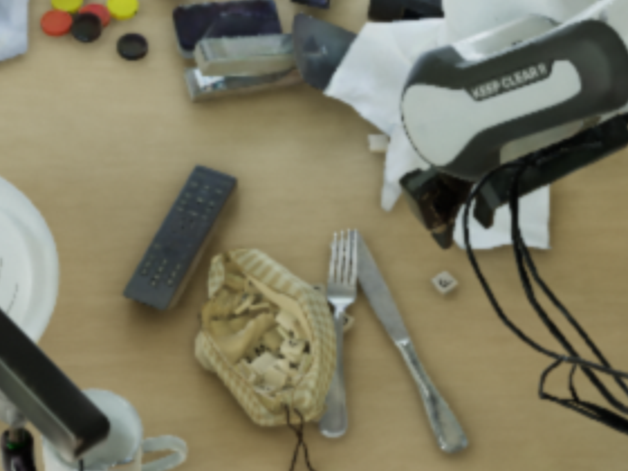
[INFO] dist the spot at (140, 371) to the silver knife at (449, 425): 0.28 m
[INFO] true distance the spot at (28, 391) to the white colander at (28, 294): 0.32 m
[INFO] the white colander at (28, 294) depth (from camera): 1.64 m
